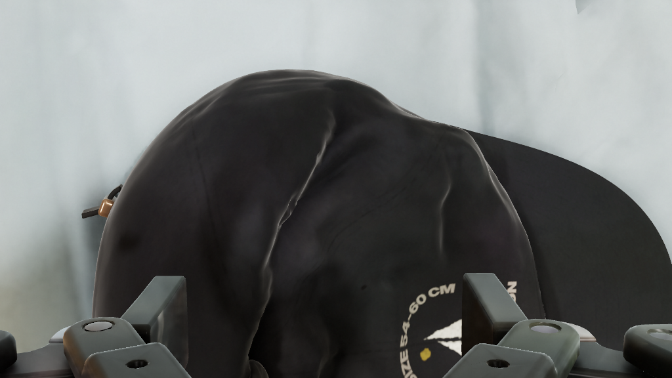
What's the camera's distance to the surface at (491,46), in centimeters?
Somewhere near 35.2 cm.
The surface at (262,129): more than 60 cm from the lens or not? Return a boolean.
False
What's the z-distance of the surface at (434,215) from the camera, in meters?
0.289 m, roughly.
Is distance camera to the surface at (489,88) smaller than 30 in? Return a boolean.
True
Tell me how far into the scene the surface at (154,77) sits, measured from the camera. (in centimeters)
32.9 cm or so.
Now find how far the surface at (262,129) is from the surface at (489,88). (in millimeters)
I get 135 mm.
